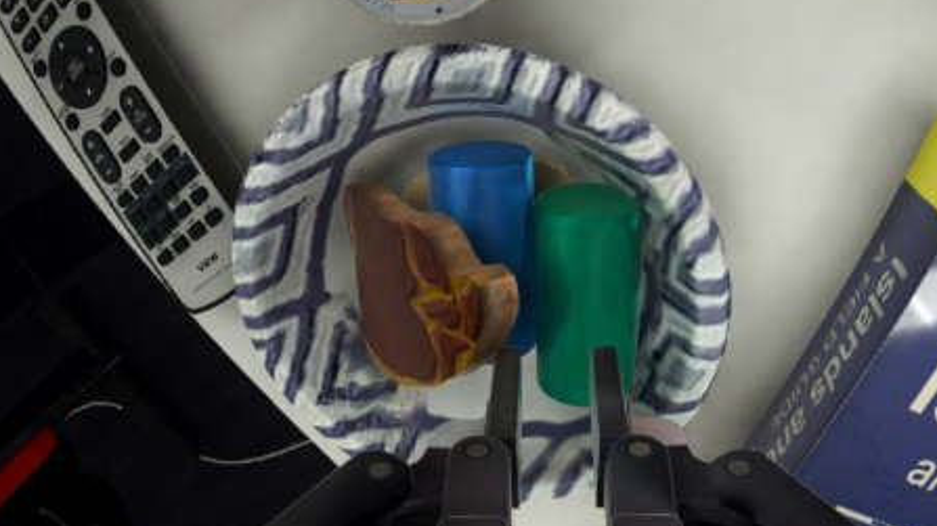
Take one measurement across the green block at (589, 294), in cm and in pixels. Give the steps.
Physical size ≈ 3.0 cm
Edges: (534, 294), (641, 294)
Size in the image = 641 - 534 = 107 px
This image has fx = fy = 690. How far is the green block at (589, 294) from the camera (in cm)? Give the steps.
Distance from the camera = focal length · physical size / size in the image = 690 · 3.0 / 107 = 19.3 cm
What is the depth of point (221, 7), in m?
0.197
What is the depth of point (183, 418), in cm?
135.1
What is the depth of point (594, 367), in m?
0.161
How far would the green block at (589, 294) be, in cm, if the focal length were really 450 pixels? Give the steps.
Distance from the camera = focal length · physical size / size in the image = 450 · 3.0 / 107 = 12.6 cm
